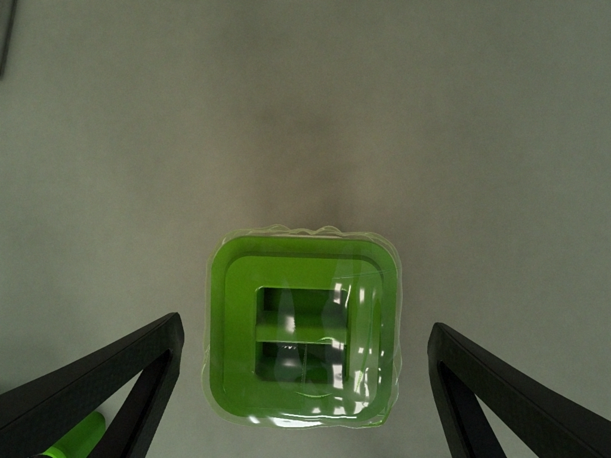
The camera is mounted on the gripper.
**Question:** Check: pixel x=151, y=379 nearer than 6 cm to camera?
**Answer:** Nope.

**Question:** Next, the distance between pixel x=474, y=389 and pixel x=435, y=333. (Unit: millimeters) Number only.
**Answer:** 22

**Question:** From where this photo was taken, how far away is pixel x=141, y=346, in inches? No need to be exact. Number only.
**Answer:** 3

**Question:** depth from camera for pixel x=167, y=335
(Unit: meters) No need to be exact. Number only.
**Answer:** 0.08

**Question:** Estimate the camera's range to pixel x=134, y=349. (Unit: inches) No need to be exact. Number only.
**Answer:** 3

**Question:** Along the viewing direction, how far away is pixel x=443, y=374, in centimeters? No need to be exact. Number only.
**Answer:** 8

